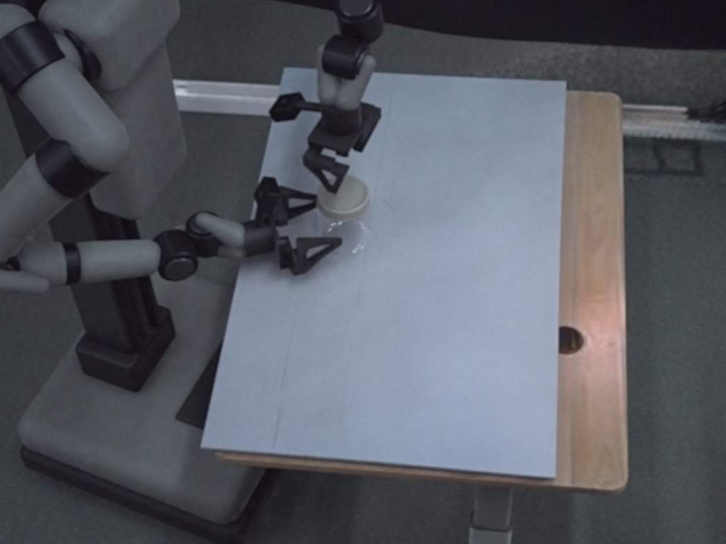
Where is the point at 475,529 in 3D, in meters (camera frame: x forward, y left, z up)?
(1.956, -0.173, -0.396)

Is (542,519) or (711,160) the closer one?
(542,519)

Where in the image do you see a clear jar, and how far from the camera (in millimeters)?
(359, 231), 1962 millimeters

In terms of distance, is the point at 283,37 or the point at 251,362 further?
the point at 283,37

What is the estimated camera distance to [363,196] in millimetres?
1944

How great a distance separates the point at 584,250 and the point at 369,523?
2.452 ft

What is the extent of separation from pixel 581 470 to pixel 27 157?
0.988m

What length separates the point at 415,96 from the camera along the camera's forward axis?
2.238 meters

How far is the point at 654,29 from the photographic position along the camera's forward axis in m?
3.230

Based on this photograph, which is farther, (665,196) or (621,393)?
(665,196)

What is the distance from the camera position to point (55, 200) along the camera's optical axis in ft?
5.535

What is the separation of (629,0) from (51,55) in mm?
1901

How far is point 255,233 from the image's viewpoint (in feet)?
6.349

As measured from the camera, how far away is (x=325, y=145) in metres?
1.805

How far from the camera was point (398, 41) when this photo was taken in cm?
333.5

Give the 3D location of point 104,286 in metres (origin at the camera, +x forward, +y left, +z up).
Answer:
(2.227, 0.453, -0.025)

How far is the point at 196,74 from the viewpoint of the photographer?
328.0 cm
